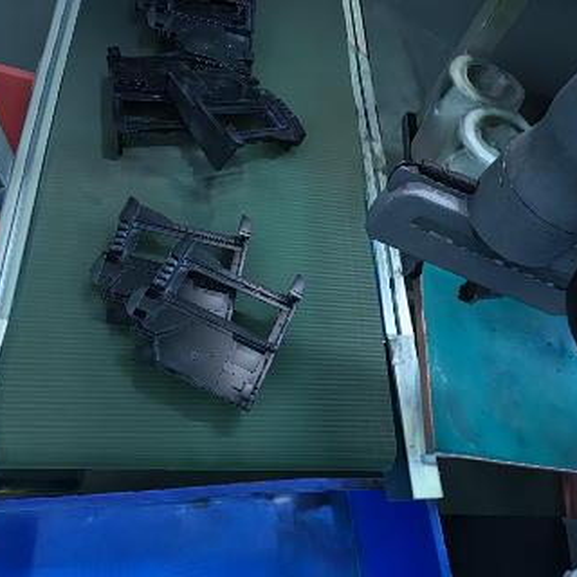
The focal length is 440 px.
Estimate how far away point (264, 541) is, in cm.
90.9
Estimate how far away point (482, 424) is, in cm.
57.2
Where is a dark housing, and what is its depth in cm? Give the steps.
Location: (238, 372)
Opposite edges: (144, 284), (279, 345)
Apparent span = √((279 - 144)² + (345 - 284)²) = 148 px
Actual span ≈ 17.6 cm
Distance = focal length × actual span / apparent span = 440 × 17.6 / 148 = 52.3 cm
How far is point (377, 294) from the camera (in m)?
0.658
